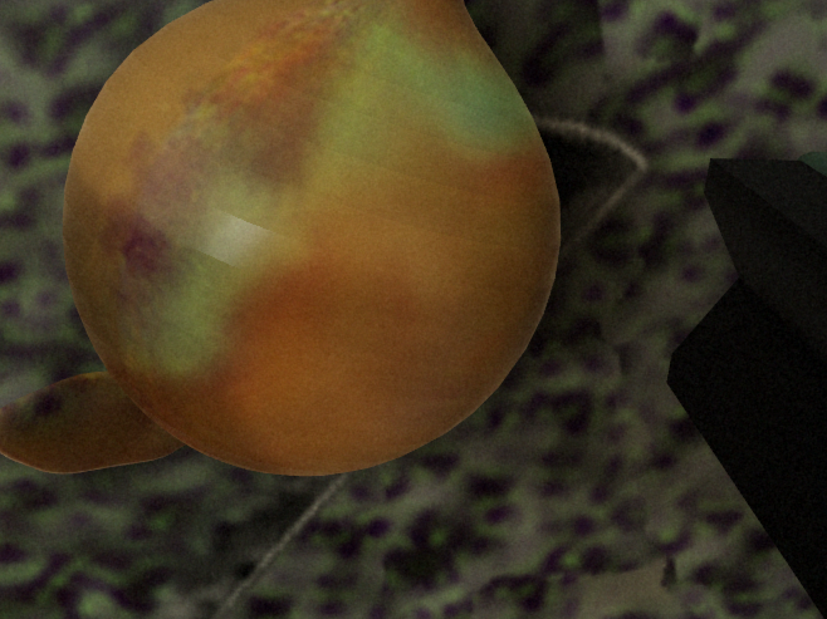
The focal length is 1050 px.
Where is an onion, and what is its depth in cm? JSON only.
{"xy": [314, 295], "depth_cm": 8.5}
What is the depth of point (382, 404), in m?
0.092
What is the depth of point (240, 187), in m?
0.085
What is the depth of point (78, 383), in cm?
11.7
